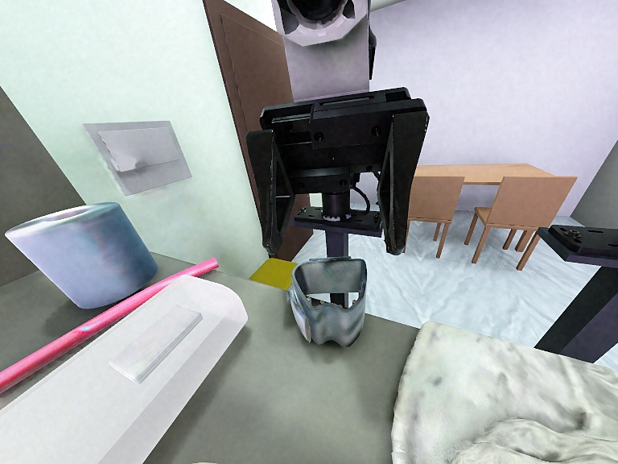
The grey curved band at column 336, row 279 closer than 20 cm to the lens? Yep
The pale blue roll at column 79, row 242 closer than 6.3 cm to the lens? Nope
The pink tube at column 70, row 342 closer than 5 cm to the lens? Nope
The point at column 236, row 73 closer than 80 cm to the lens? Nope
The point at column 279, row 293 closer than 7.4 cm to the lens? Nope
